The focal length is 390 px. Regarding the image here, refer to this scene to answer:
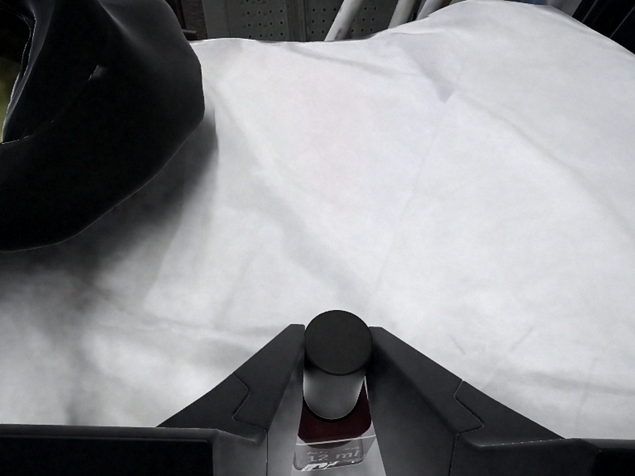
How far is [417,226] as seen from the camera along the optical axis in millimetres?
254

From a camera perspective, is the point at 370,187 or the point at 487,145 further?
the point at 487,145

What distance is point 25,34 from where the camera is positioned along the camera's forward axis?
0.16 metres

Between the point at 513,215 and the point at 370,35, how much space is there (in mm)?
287

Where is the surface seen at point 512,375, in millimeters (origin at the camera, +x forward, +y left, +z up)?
(196, -97, -69)

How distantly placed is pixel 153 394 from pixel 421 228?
178mm

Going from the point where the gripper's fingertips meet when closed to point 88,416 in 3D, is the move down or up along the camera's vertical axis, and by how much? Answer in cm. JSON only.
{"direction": "down", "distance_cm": 4.8}

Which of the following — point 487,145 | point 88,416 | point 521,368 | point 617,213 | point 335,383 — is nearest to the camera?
point 335,383

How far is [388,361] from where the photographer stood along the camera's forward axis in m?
0.08

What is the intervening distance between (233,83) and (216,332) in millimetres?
244

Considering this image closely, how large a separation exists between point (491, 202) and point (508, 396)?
13.2 cm

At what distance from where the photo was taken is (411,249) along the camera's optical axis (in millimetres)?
241

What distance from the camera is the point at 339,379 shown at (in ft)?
0.30

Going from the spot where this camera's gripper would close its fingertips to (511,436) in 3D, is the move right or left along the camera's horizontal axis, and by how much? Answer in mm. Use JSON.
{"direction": "right", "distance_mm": 23}

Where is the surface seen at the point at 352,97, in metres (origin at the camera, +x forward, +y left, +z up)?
(0.347, -0.031, 0.124)

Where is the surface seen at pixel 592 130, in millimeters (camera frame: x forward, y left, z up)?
(336, -236, 93)

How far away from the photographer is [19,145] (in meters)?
0.13

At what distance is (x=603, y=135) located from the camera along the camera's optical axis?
0.33m

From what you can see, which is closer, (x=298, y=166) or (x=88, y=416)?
(x=88, y=416)

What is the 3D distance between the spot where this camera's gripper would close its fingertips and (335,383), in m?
0.01

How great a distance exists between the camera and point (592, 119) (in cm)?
34.8

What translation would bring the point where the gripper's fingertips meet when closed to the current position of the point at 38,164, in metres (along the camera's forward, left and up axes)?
(0.034, 0.103, 0.055)

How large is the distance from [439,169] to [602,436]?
0.603 feet

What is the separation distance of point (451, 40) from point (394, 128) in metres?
0.18

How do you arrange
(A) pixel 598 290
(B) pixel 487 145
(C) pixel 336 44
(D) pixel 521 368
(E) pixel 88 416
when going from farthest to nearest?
(C) pixel 336 44, (B) pixel 487 145, (A) pixel 598 290, (D) pixel 521 368, (E) pixel 88 416

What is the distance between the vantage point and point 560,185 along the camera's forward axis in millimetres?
281

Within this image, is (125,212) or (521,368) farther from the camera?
(125,212)
